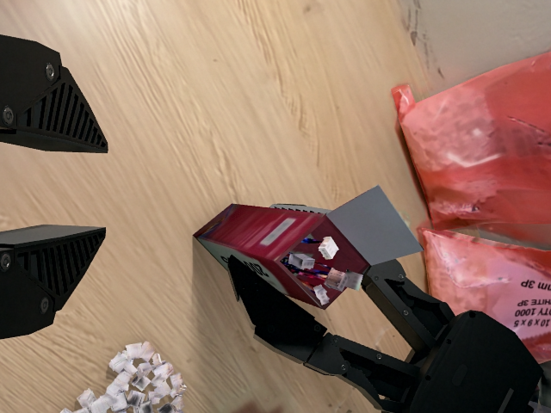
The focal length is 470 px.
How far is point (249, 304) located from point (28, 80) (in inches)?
7.40

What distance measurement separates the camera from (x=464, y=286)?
0.443 meters

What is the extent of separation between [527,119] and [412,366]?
8.78 inches

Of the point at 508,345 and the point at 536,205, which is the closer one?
the point at 508,345

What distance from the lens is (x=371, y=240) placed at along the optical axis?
0.258m

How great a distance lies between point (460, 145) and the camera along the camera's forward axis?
421 millimetres

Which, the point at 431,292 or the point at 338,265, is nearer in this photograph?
the point at 338,265

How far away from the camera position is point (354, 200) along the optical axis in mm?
243

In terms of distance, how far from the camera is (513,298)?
1.427 feet

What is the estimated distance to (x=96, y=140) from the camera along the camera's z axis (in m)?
0.188

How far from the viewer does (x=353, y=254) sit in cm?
27.5

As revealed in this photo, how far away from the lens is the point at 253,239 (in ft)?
0.914

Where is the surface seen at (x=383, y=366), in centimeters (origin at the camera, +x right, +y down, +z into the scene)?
(6.4, 9.5, 28.5)

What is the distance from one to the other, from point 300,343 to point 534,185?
0.270 meters

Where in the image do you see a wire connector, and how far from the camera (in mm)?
(328,248), 252 mm

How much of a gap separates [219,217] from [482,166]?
0.232 meters

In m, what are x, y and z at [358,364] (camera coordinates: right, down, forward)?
(0.050, 0.095, 0.286)
